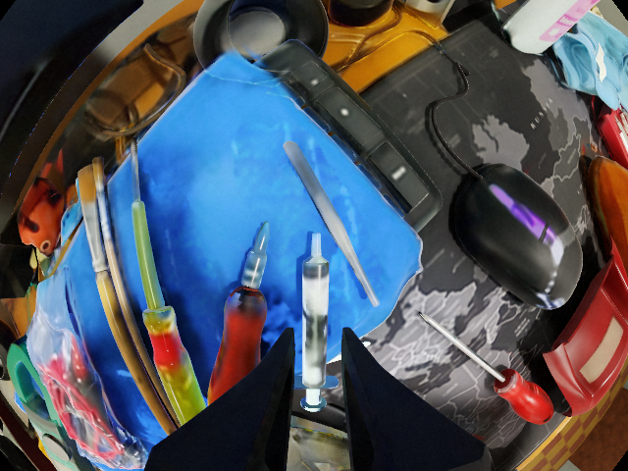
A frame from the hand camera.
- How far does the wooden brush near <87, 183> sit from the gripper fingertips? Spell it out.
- fourteen centimetres
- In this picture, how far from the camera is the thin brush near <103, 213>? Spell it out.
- ten centimetres
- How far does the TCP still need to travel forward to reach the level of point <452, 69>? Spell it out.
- eleven centimetres
